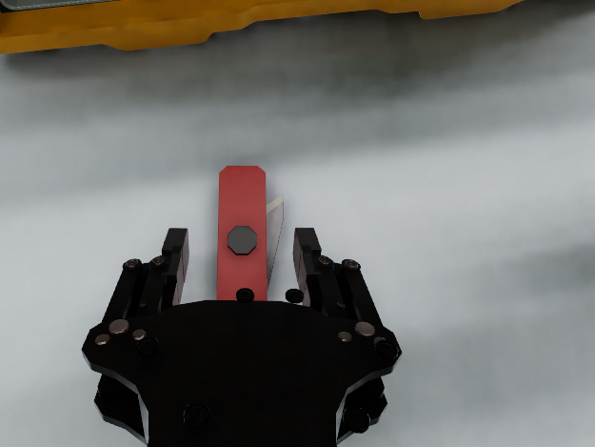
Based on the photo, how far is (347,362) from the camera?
115 millimetres

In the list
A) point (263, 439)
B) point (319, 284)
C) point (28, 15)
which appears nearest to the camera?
point (263, 439)

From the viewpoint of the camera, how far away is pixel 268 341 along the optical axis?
0.118 m

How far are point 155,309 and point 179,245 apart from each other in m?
0.038

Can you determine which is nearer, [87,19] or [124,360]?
[124,360]

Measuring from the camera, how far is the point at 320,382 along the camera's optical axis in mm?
108

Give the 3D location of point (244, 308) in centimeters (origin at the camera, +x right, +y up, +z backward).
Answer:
(-1.7, -2.7, -12.8)

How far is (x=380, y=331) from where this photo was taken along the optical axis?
0.415 ft

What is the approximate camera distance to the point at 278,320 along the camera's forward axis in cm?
12.5

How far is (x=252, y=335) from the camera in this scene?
0.119 meters

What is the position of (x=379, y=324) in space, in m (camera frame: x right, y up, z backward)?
(0.024, -0.030, -0.129)

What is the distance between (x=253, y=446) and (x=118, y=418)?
0.049 metres

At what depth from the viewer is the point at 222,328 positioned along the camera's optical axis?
0.120m

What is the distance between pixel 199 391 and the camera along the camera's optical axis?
0.101m

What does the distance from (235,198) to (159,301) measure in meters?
0.081

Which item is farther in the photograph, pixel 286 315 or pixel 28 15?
pixel 28 15

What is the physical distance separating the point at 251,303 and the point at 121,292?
0.046 metres

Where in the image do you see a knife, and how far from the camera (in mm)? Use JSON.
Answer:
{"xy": [247, 256], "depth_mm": 196}
